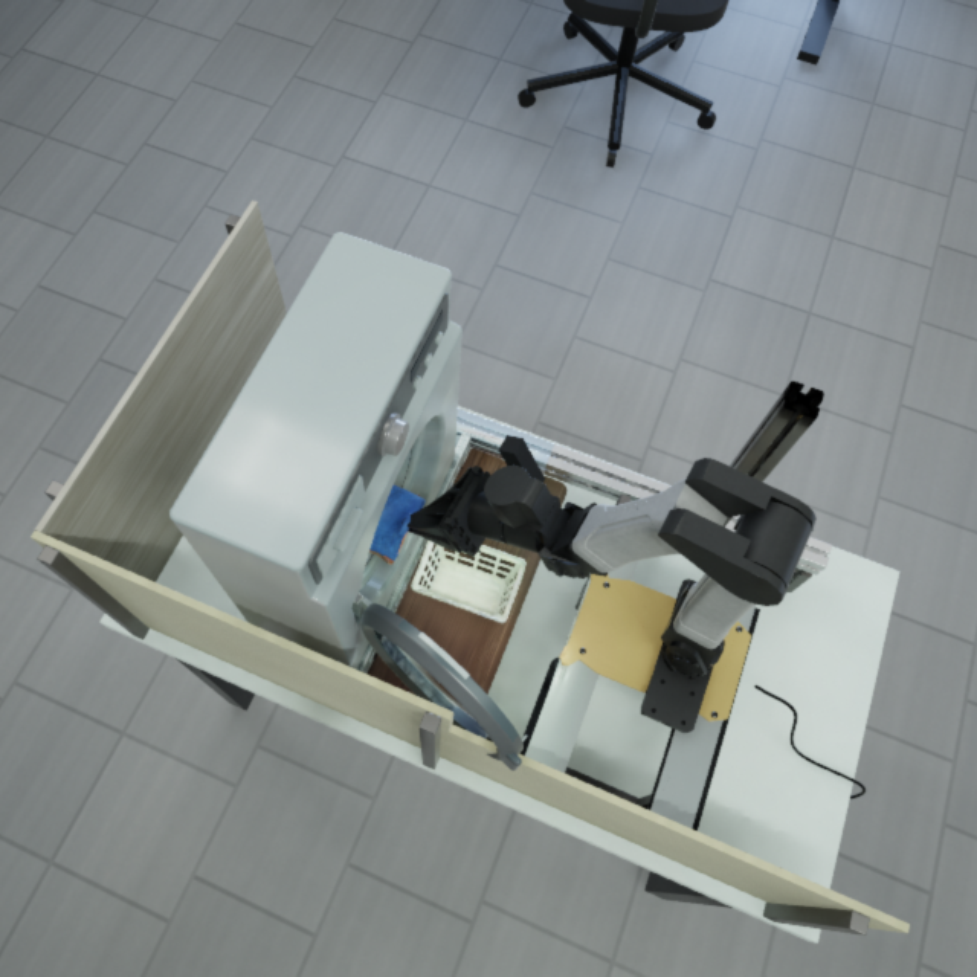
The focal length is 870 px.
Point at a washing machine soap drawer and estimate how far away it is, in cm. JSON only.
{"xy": [350, 522], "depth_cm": 88.0}
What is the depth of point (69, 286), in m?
2.572
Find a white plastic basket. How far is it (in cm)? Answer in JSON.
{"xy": [486, 588], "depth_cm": 129.8}
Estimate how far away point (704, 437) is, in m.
2.382
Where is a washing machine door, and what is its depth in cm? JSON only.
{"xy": [414, 663], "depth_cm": 109.3}
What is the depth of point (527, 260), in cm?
262.2
